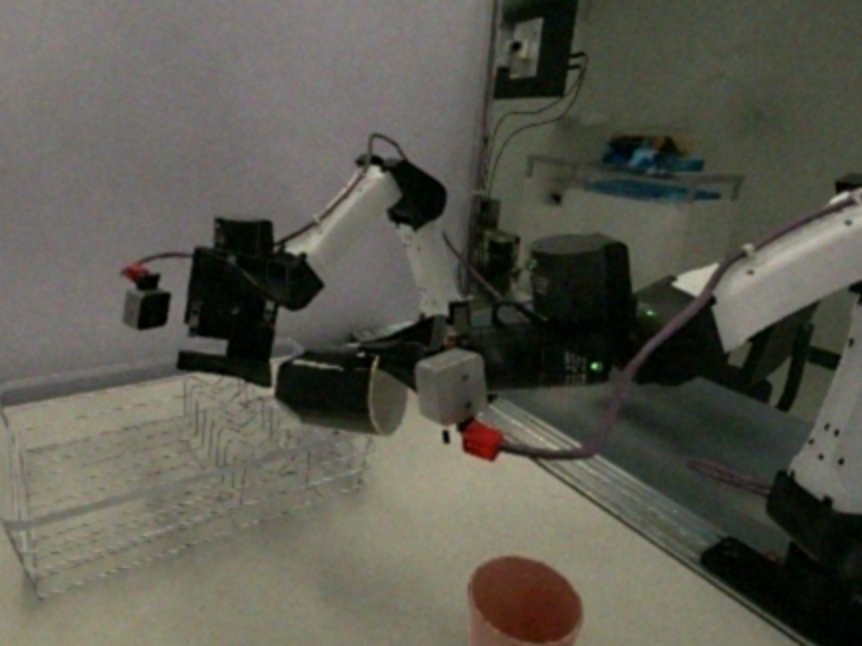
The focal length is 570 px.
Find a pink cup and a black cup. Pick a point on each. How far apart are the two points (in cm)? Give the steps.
Pink cup: pixel (505, 601), depth ≈ 49.1 cm
Black cup: pixel (345, 395), depth ≈ 50.6 cm
Offset across the image ≈ 22.2 cm
Depth offset = 50.6 - 49.1 = 1.5 cm
Total distance = √(offset across the image² + depth offset²) = √(22.2² + 1.5²) = 22.3 cm
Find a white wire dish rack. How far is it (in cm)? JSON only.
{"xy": [43, 519], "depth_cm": 51.0}
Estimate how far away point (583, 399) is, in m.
1.05
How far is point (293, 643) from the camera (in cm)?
53.9
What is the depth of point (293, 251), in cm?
78.0
